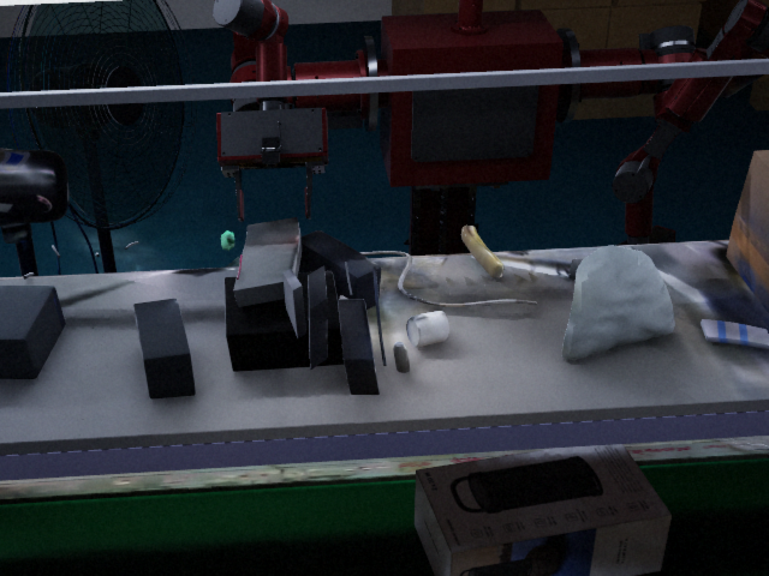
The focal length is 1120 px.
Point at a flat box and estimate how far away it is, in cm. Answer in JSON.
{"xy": [261, 249], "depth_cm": 157.5}
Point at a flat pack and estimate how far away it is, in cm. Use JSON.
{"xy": [725, 334], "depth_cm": 151.1}
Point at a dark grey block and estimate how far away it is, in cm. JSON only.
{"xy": [9, 313], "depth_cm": 149.3}
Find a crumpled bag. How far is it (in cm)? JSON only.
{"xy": [631, 304], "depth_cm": 144.2}
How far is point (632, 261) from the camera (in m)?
1.429
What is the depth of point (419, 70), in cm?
198.5
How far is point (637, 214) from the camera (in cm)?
194.3
